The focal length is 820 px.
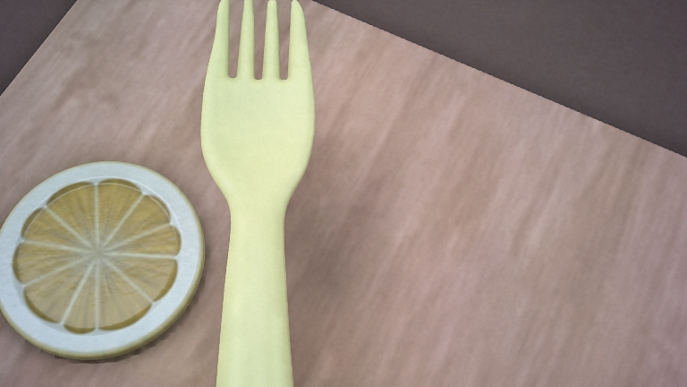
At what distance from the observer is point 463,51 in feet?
0.927

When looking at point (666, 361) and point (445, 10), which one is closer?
point (666, 361)

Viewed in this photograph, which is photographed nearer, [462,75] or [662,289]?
[662,289]

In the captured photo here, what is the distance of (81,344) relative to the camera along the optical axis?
0.215 m

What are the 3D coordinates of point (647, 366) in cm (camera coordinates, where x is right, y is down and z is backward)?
(8.2, 4.7, -22.1)

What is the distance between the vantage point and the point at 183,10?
0.267 metres

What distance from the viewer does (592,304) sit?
0.749 feet

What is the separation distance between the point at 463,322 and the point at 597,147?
0.232 ft

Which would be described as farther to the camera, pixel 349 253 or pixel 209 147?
pixel 349 253

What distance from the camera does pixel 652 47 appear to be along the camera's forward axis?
0.938ft

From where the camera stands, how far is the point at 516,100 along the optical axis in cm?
25.6

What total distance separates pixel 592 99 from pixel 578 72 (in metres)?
0.012

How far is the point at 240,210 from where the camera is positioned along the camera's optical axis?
182 millimetres

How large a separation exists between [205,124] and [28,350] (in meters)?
0.082

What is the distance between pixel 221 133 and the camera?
0.630 ft

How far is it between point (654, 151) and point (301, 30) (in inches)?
4.66

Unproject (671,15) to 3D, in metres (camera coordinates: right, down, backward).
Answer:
(0.117, -0.063, -0.292)

